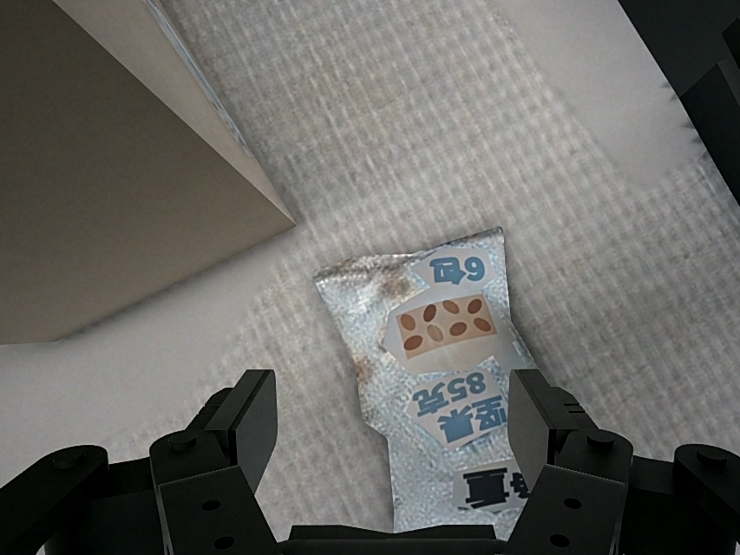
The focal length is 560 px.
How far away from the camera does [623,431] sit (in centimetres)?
30.0

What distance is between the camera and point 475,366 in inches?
11.21

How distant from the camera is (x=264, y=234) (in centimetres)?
31.5

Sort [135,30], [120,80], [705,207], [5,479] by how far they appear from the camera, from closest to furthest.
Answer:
[120,80] → [135,30] → [705,207] → [5,479]

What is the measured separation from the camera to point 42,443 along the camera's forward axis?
0.33 meters

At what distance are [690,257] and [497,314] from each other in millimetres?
116

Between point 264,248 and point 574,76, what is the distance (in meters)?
0.21

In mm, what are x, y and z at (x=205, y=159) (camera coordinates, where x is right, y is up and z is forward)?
(-57, 41, 199)

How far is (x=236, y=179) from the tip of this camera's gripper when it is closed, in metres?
0.12

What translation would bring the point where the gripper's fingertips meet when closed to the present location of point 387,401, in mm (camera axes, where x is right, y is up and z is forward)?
(3, -32, 147)

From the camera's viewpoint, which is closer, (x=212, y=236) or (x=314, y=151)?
(x=212, y=236)

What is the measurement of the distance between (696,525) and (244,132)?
30.5cm

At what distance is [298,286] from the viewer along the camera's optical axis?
325 mm

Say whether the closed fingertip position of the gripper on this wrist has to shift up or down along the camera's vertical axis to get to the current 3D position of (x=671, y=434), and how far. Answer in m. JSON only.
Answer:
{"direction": "down", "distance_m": 0.052}

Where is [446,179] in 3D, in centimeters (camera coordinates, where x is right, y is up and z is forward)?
(4.5, 5.7, 32.4)

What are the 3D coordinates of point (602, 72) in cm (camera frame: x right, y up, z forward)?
(13.7, 12.0, 32.2)

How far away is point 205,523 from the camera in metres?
0.08

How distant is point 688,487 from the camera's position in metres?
0.10

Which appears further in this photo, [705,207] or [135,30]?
[705,207]

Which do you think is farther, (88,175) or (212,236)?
(212,236)

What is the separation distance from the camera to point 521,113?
0.32 metres

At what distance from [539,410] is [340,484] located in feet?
0.71

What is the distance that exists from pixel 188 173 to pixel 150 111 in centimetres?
4.7

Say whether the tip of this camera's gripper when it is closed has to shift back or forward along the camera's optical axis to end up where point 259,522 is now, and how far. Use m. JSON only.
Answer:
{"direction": "back", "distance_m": 0.075}

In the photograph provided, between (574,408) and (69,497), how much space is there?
0.10 meters

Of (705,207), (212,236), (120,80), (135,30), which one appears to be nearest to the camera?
(120,80)

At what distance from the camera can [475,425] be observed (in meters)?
0.28
